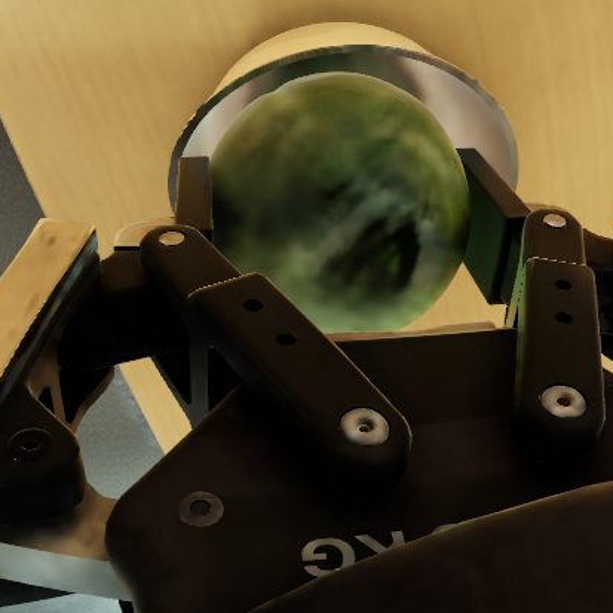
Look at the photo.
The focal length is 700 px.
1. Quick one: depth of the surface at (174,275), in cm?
Roughly 11.2 centimeters from the viewpoint.
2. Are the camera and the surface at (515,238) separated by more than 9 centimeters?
Yes
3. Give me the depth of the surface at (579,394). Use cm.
Its depth is about 8.5 centimeters.
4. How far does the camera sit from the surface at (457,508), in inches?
It's about 3.1 inches away.
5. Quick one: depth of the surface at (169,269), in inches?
4.5 inches.
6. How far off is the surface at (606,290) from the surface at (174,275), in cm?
Just about 8.3 centimeters.
